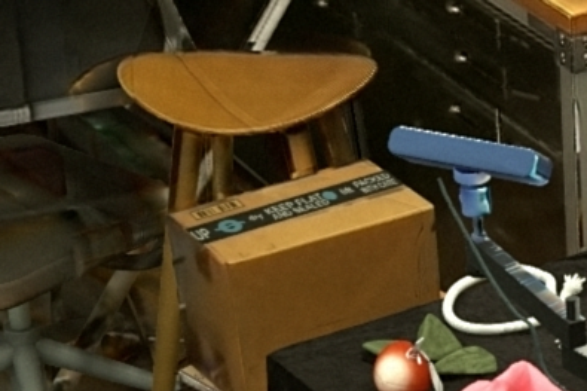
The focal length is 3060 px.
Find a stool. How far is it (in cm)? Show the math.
Pixel: (189, 101)
Endpoints: (173, 128), (377, 69)
Size in the image = √((377 − 173)² + (128 − 69)²) = 212 px
Physical size ≈ 34.2 cm
Depth = focal length × physical size / size in the image = 3060 × 34.2 / 212 = 493.6 cm
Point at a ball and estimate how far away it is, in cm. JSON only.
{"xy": [406, 369], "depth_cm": 377.7}
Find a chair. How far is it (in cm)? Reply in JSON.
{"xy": [15, 286], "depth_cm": 509.2}
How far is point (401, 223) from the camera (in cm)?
446.3
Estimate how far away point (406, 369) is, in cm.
377.7
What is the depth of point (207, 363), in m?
4.550
